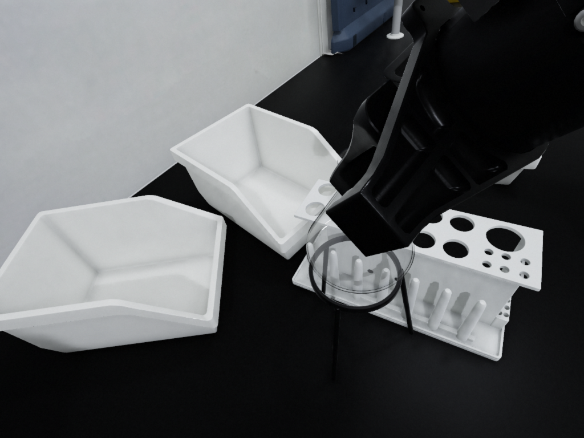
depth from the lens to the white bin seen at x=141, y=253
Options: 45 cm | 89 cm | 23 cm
45 cm
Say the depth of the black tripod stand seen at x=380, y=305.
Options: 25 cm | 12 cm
25 cm
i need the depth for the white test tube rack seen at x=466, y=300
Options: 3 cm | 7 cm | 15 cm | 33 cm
33 cm
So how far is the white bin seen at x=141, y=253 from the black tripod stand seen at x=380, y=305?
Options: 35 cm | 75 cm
35 cm
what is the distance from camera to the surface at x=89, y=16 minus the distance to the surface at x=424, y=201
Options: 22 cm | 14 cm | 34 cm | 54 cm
34 cm
